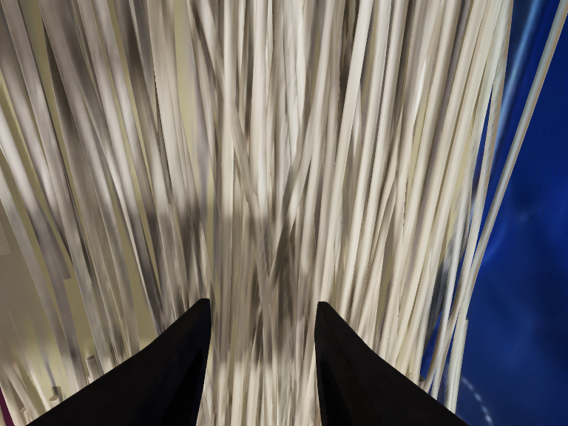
Judge whether point (x=378, y=227) lies more than 7 centimeters away from the camera. Yes or no? Answer: Yes
Find the depth of the thin stick at (x=357, y=60). Answer: 9.0 centimeters
Tell me the distance from the viewpoint to point (x=336, y=219). Answer: 11.2 centimeters
